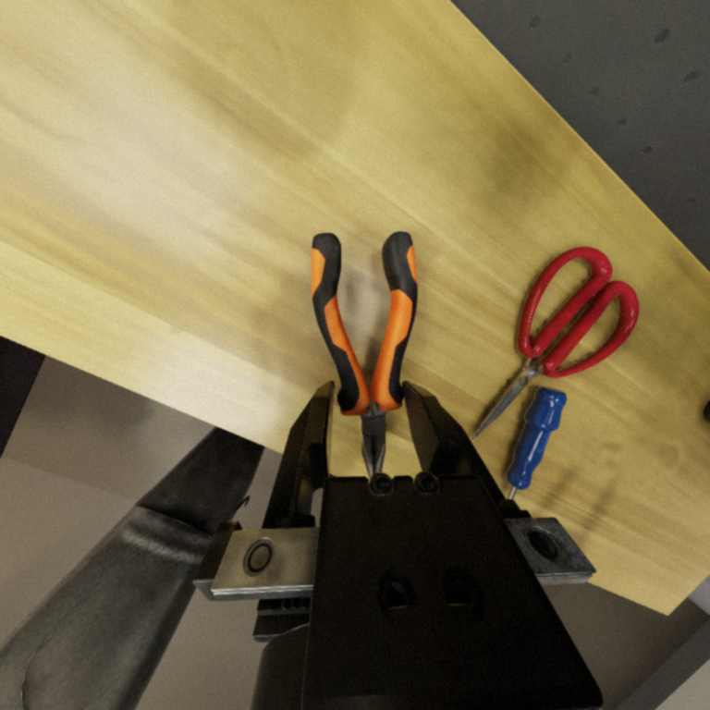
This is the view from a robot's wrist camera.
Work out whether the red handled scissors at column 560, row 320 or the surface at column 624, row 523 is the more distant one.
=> surface at column 624, row 523
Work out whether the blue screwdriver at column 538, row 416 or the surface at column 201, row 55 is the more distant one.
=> blue screwdriver at column 538, row 416
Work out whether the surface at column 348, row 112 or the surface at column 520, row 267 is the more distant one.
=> surface at column 520, row 267
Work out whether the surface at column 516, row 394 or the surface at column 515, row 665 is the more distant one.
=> surface at column 516, row 394
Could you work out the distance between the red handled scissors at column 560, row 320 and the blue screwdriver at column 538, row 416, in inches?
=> 2.9
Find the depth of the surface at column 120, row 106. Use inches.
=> 4.4
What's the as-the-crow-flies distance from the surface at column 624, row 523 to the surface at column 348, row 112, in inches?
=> 17.5
